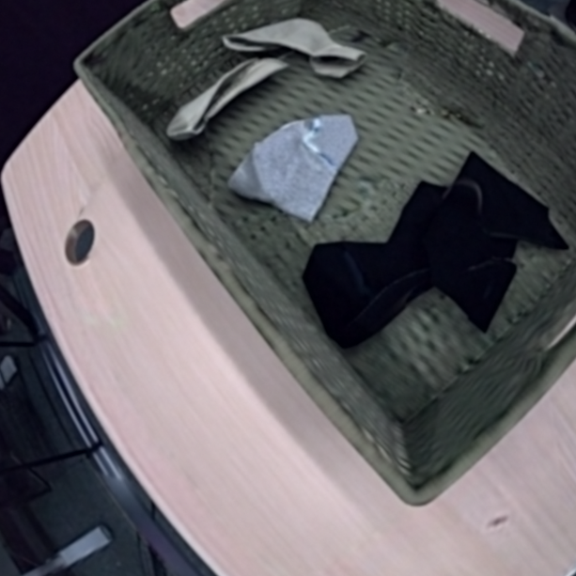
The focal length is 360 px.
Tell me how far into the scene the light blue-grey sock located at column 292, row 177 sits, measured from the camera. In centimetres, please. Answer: Around 26.9 centimetres.
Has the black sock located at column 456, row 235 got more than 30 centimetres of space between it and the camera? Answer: no
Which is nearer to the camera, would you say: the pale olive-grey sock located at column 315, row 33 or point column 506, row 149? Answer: That's point column 506, row 149.
